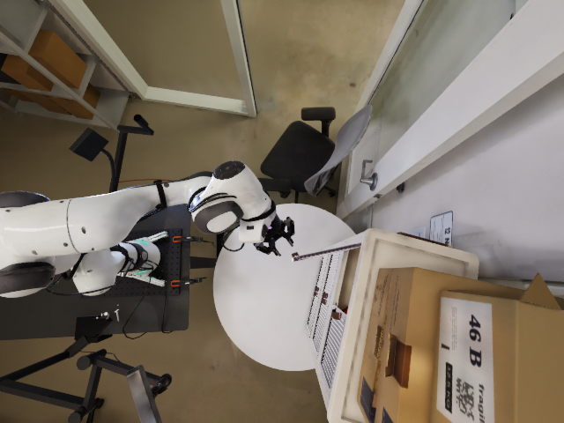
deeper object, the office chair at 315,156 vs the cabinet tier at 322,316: The office chair.
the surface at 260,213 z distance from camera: 23.9 in.
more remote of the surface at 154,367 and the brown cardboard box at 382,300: The surface at 154,367.
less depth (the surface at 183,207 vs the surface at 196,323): The surface at 183,207.
